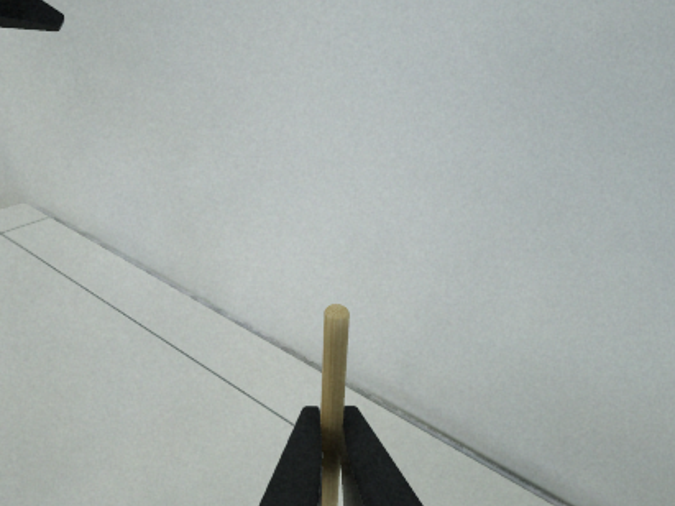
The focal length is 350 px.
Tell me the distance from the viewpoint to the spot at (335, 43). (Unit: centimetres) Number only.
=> 32.4
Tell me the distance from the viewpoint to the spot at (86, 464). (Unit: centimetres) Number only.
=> 35.7
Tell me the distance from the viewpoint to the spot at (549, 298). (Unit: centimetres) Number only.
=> 36.2
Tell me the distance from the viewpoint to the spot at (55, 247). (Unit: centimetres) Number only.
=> 58.8
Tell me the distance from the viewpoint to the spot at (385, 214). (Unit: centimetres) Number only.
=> 38.6
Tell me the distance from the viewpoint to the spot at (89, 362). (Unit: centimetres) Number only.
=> 44.0
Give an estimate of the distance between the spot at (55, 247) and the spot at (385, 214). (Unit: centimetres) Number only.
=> 59.5
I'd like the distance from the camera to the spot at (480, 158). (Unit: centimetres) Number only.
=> 32.7
